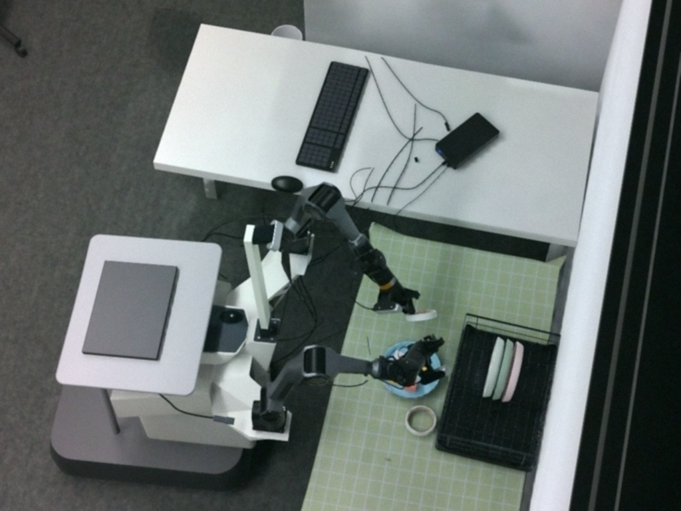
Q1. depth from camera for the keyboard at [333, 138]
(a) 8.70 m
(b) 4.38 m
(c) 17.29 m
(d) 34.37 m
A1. b

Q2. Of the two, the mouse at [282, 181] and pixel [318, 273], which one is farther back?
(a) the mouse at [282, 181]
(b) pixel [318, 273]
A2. b

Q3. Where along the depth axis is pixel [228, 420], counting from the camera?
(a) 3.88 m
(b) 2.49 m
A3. a

